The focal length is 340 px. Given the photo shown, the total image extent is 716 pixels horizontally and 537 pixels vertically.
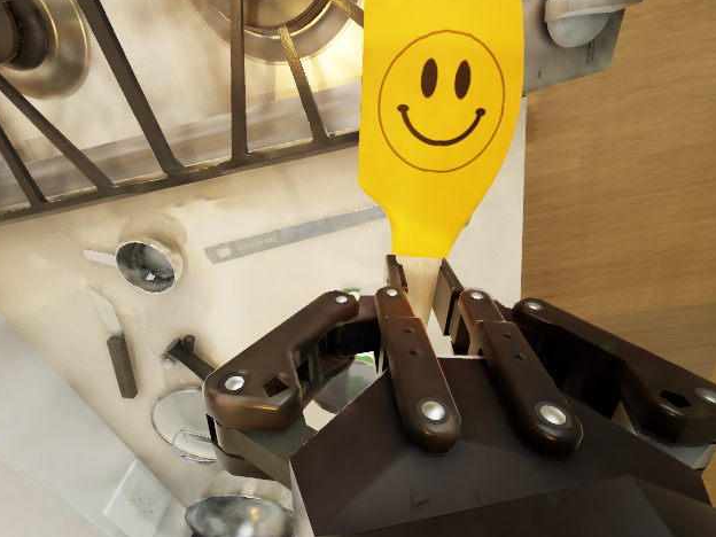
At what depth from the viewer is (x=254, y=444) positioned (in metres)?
0.08

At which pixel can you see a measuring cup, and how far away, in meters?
(149, 271), 0.379 meters

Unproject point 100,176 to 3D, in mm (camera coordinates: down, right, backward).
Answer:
(-79, -220, -287)

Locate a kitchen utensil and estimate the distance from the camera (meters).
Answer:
(123, 366), 0.448 meters

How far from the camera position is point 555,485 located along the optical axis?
64 millimetres

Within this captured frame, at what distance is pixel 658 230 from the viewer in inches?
51.36

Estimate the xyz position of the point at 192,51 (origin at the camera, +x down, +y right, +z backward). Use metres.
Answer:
(-0.194, -0.149, -0.301)

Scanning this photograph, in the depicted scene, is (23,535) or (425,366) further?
(23,535)

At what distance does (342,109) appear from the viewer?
30.0 cm

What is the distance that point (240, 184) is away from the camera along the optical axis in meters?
0.33

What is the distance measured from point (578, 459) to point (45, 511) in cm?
66.8

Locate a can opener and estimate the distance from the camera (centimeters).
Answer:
[186, 348], 42.6 centimeters

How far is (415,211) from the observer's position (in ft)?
0.46

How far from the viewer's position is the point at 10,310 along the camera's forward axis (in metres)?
0.42

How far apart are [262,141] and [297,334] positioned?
25.9 centimetres

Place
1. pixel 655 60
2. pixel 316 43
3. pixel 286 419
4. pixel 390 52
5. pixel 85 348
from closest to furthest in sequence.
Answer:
1. pixel 286 419
2. pixel 390 52
3. pixel 316 43
4. pixel 85 348
5. pixel 655 60

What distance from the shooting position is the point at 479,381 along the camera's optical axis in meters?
0.09

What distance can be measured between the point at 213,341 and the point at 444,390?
0.42 meters

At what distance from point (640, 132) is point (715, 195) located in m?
0.41

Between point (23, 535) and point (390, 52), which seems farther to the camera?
point (23, 535)
